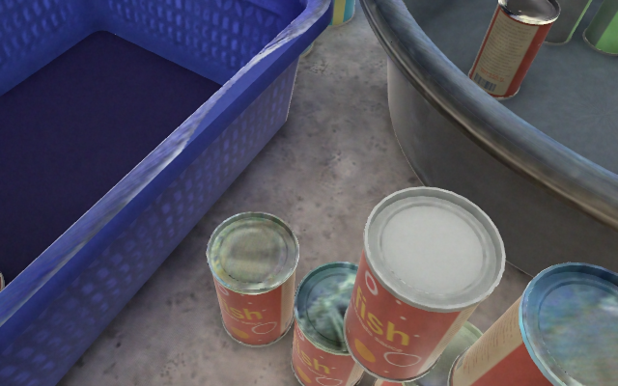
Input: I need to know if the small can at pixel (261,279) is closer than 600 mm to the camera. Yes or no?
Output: yes
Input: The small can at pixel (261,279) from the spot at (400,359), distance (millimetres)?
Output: 88
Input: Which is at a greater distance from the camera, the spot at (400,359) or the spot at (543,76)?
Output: spot at (543,76)
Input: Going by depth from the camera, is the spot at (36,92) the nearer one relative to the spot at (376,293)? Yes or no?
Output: no
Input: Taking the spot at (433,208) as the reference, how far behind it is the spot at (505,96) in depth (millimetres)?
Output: 279
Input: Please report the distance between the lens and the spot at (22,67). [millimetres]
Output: 458
